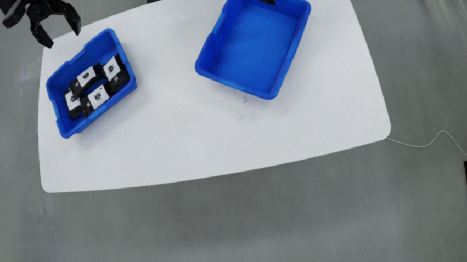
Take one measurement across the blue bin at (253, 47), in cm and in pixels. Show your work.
Real size ≈ 24.1 cm
Opposite edges: (216, 23), (295, 54)
Apparent size = √((295 − 216)² + (54 − 23)²) = 85 px
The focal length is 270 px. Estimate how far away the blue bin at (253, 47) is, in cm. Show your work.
Depth = focal length × real size ÷ apparent size = 270 × 24.1 ÷ 85 = 76.6 cm
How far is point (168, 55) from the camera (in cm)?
78.6
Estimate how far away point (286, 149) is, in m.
0.706
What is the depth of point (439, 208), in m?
1.306
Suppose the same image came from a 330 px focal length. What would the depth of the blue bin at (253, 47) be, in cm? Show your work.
Depth = focal length × real size ÷ apparent size = 330 × 24.1 ÷ 85 = 93.6 cm
